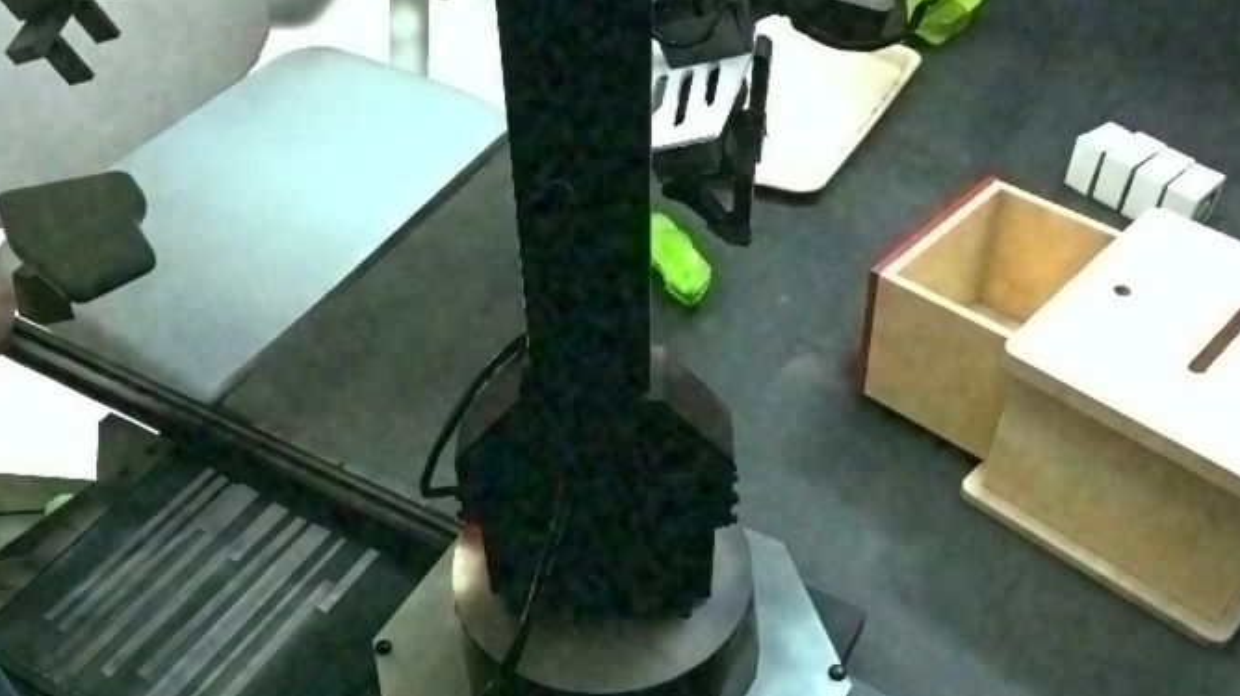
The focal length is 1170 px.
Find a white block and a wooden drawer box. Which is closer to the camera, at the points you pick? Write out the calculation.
White block: pixel (1125, 156), depth ~ 77.8 cm
Wooden drawer box: pixel (1031, 333), depth ~ 56.7 cm
Depths: 56.7 < 77.8
Closer: wooden drawer box
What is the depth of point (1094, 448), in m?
0.56
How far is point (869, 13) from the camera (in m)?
0.58
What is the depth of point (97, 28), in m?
0.88
